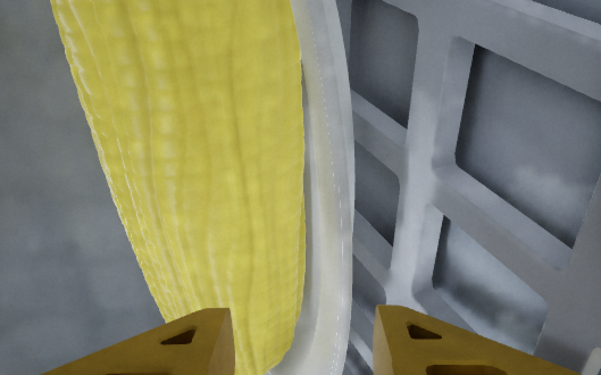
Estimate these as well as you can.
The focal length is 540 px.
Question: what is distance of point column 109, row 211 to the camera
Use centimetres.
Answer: 25.4 centimetres.

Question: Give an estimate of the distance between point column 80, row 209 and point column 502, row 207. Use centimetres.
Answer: 20.7 centimetres.

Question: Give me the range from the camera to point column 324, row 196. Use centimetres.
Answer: 9.8 centimetres.

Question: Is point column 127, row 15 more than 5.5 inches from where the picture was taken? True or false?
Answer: False.

